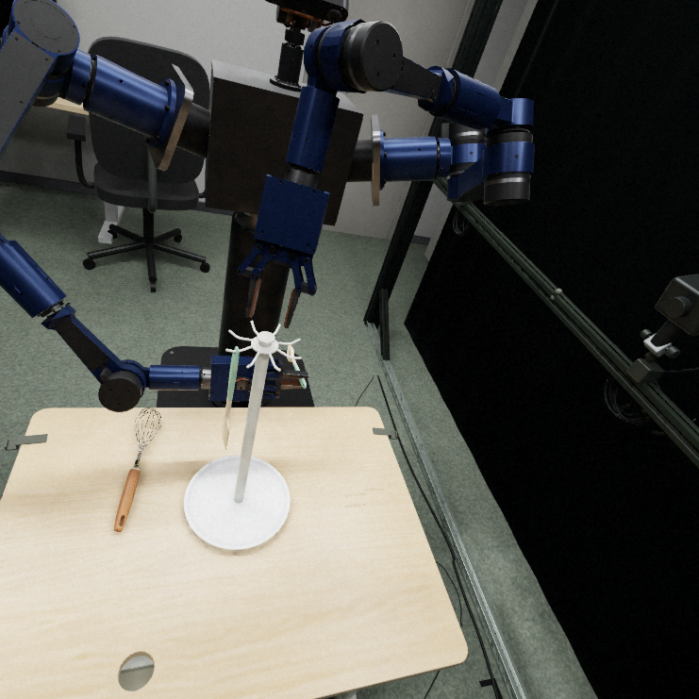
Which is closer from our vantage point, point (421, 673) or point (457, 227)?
point (421, 673)

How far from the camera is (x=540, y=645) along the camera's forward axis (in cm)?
142.3

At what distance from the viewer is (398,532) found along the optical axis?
0.931 metres

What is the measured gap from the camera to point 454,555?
1579 millimetres

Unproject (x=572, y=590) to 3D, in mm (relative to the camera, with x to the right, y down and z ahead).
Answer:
(738, 800, 1452)

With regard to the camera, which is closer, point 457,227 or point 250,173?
point 250,173

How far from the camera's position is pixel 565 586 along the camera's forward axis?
4.848 feet

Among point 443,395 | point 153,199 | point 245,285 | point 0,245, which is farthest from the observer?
point 443,395

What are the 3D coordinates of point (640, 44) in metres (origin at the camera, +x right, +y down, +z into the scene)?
(0.881, -0.925, 1.318)

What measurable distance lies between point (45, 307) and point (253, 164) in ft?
1.515

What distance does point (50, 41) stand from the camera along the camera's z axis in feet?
2.099

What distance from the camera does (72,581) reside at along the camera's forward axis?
70.7 centimetres

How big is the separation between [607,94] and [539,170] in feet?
1.057

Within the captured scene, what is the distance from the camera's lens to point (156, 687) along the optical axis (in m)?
0.636

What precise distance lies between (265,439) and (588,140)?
4.724 ft

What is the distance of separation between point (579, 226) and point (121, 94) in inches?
55.42

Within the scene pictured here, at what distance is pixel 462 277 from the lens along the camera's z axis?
2.145m
